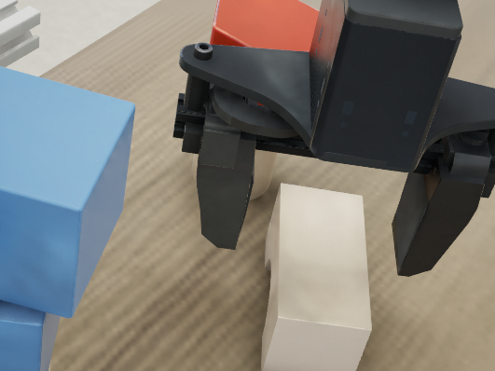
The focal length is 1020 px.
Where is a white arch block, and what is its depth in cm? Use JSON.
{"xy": [320, 245], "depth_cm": 33.5}
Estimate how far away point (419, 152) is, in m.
0.27
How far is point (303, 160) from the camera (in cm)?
41.2
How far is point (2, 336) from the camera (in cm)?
17.7
